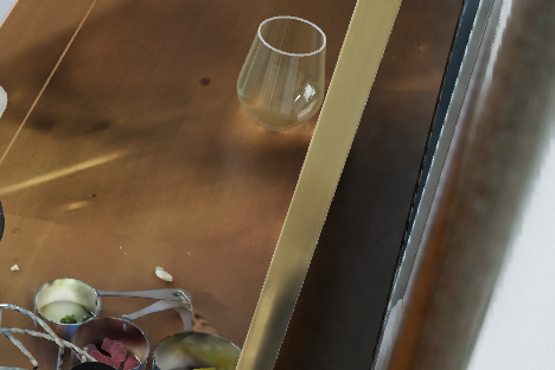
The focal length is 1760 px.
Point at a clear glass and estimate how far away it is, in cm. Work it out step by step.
Location: (279, 87)
Opposite edges: (279, 131), (283, 16)
Apparent size = sqrt((283 - 279)^2 + (131 - 16)^2) = 115 px
Physical size: about 12.1 cm
Depth = focal length * physical size / apparent size = 1760 * 12.1 / 115 = 185.2 cm
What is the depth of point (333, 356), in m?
1.625
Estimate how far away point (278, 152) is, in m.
1.850
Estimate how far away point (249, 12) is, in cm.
204.8
